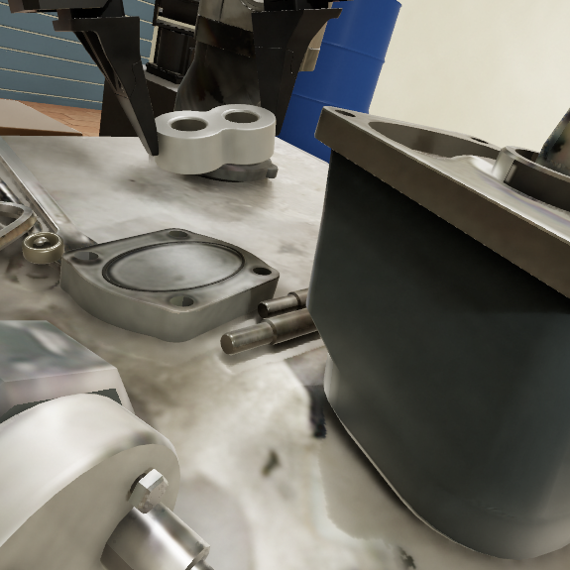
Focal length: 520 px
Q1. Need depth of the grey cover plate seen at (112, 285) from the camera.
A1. 23 centimeters

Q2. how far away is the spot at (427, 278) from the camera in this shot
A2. 16 centimeters

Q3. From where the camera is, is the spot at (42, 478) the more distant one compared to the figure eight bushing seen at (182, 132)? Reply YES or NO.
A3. NO

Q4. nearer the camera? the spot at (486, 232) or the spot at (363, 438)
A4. the spot at (486, 232)

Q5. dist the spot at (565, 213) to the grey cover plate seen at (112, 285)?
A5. 18 centimeters

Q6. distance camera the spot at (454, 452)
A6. 16 centimeters

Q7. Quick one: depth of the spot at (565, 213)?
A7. 14 centimeters

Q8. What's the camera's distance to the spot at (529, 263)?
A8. 13 centimeters

